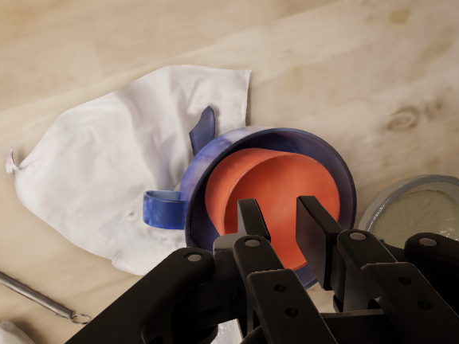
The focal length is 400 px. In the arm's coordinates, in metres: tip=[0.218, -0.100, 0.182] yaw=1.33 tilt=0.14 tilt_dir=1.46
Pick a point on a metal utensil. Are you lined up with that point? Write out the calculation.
Metal utensil: pixel (57, 309)
Spot straight below the gripper: (227, 169)
Error right in the image ≈ -0.118 m
Error up in the image ≈ -0.095 m
Image right, in the arm's axes = (cos(yaw), sin(yaw)) = (cos(1.33), sin(1.33)) = (0.238, 0.971)
Image up, in the arm's axes = (-sin(yaw), cos(yaw)) = (-0.971, 0.238)
Move = error right × image right + error up × image up = -0.118 × (0.238, 0.971) + (-0.095) × (-0.971, 0.238) = (0.064, -0.137) m
Goal = tip + move = (0.218, -0.100) + (0.064, -0.137) = (0.282, -0.237) m
Length of the move = √(0.064² + (-0.137)²) = 0.151 m
Lined up (within 0.02 m)? 0.151 ≥ 0.02, so no
